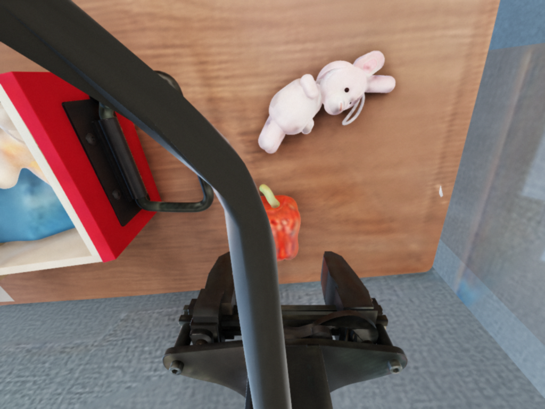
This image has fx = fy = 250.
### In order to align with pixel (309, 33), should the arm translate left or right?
The answer is right.

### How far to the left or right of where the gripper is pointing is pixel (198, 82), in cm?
My estimate is 6.4 cm to the left.

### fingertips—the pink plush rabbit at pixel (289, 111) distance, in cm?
Distance is 10.9 cm.

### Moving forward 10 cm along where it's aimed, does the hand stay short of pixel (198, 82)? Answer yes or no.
No

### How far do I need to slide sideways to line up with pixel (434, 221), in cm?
I'd say 16.1 cm to the right.

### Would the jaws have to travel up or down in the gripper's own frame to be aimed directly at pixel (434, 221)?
It's down.

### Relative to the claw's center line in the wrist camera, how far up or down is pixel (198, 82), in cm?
Nudge it 11.4 cm up.

